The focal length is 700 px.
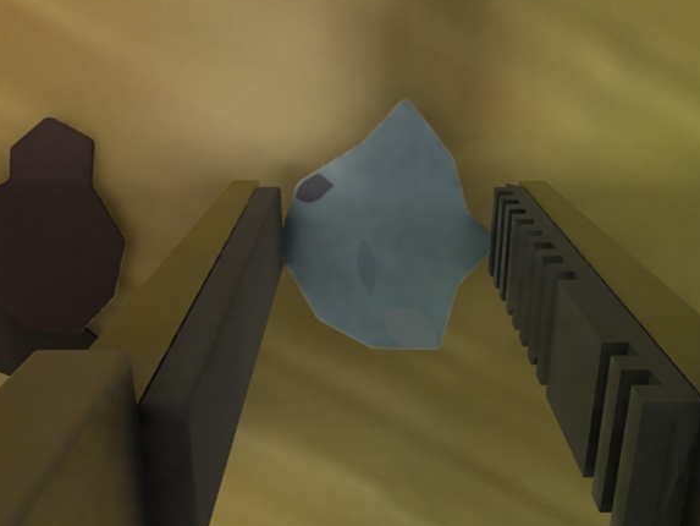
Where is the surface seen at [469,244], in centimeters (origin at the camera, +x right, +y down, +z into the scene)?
(1.6, -0.3, 9.4)

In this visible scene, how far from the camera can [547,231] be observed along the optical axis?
7.4cm

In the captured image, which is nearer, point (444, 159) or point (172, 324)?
point (172, 324)

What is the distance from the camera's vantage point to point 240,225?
77 millimetres

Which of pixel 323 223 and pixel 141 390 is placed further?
pixel 323 223

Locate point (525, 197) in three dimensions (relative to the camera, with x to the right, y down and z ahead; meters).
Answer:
(0.022, -0.008, 0.087)

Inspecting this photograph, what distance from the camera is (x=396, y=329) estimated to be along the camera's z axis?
9.7 cm

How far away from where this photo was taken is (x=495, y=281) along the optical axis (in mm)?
91

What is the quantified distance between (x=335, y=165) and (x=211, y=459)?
50mm

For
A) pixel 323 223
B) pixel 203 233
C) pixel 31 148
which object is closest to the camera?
pixel 203 233

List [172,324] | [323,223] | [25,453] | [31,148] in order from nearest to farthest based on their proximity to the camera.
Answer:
[25,453] → [172,324] → [323,223] → [31,148]

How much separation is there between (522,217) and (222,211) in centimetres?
3.5

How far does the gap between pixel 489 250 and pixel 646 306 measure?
39mm

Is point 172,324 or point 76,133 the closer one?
point 172,324

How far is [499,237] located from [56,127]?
8.5cm

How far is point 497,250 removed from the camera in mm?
89

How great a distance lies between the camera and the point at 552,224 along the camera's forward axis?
77 millimetres

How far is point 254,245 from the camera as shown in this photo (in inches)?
2.82

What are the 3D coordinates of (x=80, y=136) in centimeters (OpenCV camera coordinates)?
(-4.9, -2.3, 12.8)

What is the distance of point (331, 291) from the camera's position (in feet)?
0.315

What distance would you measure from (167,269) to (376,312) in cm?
3.9

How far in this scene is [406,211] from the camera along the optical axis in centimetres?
9.3
